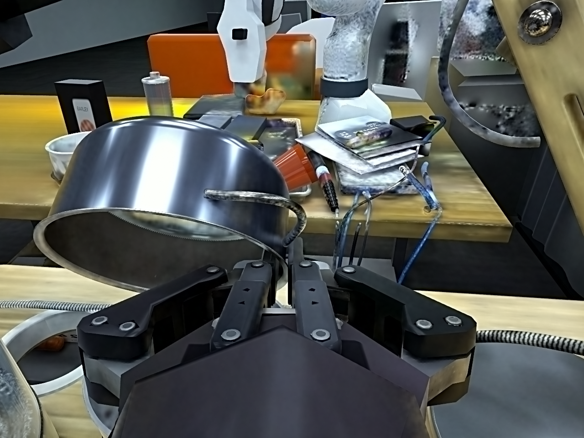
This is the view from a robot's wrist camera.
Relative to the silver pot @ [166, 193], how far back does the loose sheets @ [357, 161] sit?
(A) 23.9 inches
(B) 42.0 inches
(A) 23.9 inches
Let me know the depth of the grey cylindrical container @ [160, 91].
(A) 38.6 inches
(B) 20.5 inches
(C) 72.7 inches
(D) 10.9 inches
(A) 38.6 inches
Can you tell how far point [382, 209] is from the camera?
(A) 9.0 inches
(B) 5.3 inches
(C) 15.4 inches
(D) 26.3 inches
(D) 26.3 inches
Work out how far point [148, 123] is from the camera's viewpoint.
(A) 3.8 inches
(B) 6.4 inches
(B) 6.4 inches
